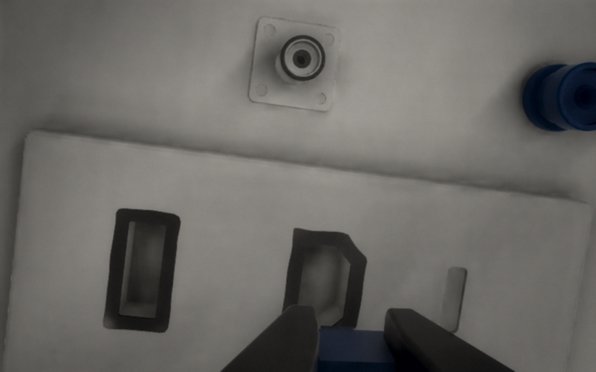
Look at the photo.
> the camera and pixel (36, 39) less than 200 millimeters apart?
Yes.
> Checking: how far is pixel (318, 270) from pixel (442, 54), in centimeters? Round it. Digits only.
5
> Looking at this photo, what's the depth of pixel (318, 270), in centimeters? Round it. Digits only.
15
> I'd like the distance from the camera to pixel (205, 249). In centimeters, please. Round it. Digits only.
13
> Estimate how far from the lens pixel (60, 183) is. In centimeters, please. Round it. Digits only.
13
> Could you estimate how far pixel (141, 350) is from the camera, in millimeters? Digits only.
133
